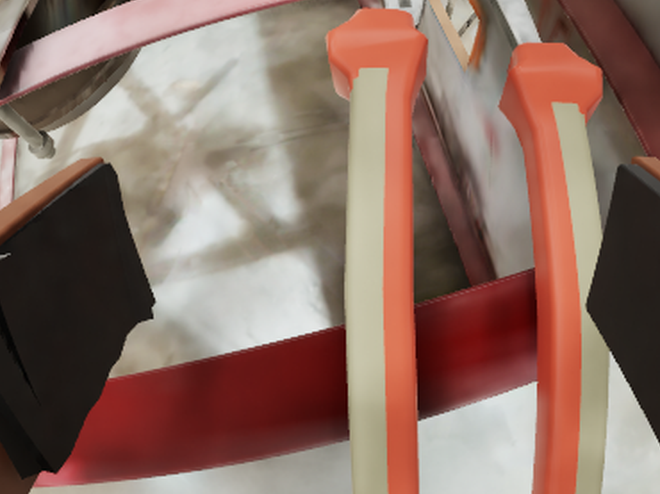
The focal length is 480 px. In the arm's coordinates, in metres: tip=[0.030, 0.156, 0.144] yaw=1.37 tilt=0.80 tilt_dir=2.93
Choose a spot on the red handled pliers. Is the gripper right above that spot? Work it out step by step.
Red handled pliers: pixel (379, 277)
Going straight down, the gripper lands at: (367, 298)
Gap right in the image ≈ 0.002 m
Gap up in the image ≈ 0.005 m
Image right, in the arm's axes = (cos(yaw), sin(yaw)) = (cos(1.37), sin(1.37)) = (0.199, 0.980)
Image up, in the arm's axes = (-sin(yaw), cos(yaw)) = (-0.980, 0.199)
Move = gap right × image right + gap up × image up = 0.002 × (0.199, 0.980) + 0.005 × (-0.980, 0.199) = (-0.005, 0.003) m
Target = tip + move = (0.030, 0.156) + (-0.005, 0.003) = (0.025, 0.159) m
Distance to move = √((-0.005)² + 0.003²) = 0.006 m
Lined up (within 0.02 m)? 0.006 < 0.02, so yes
